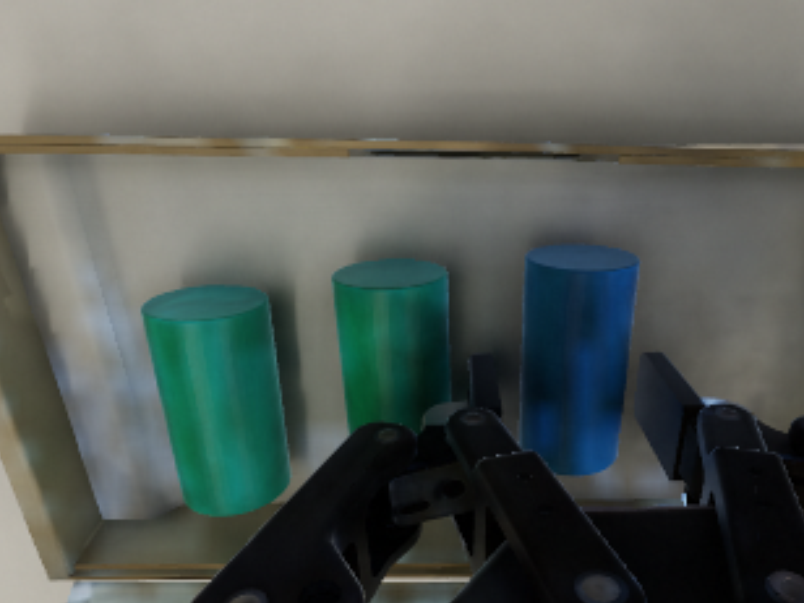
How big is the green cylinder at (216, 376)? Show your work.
Actual span ≈ 6.6 cm
Opposite edges: (201, 284), (239, 514)
Apparent span = √((239 − 201)² + (514 − 284)²) = 233 px
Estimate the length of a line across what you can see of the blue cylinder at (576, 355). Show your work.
Actual span ≈ 6.4 cm
Opposite edges: (569, 474), (583, 245)
Apparent span = √((583 − 569)² + (474 − 245)²) = 229 px
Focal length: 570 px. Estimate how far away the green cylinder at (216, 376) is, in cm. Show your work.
Distance = focal length × actual span ÷ apparent span = 570 × 6.6 ÷ 233 = 16.1 cm
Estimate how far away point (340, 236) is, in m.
0.161
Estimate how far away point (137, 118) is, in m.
0.162
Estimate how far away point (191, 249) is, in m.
0.161
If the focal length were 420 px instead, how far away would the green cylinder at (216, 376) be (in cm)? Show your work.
Distance = focal length × actual span ÷ apparent span = 420 × 6.6 ÷ 233 = 11.9 cm
